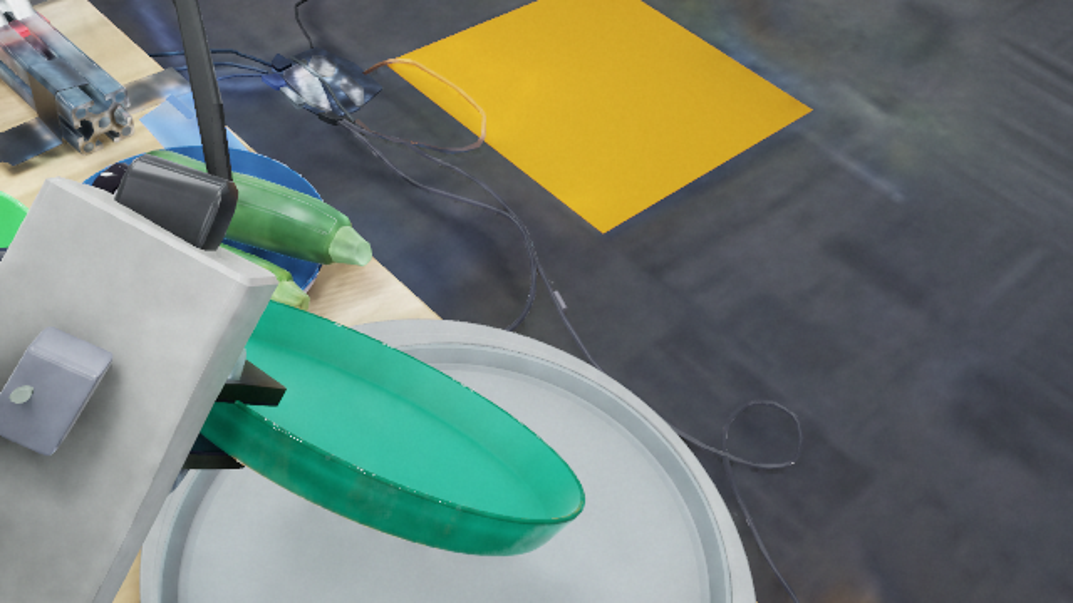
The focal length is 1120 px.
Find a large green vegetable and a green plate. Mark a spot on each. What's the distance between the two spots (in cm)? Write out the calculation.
Large green vegetable: pixel (280, 220), depth ≈ 72.2 cm
Green plate: pixel (376, 448), depth ≈ 44.2 cm
Difference in the image plane ≈ 15.0 cm
Depth difference = 72.2 - 44.2 = 28.0 cm
Distance = sqrt(difference in the image plane^2 + depth difference^2) = sqrt(15.0^2 + 28.0^2) = 31.8 cm
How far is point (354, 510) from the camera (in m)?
0.359
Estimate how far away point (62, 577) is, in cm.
18.6
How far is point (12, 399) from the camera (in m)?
0.175
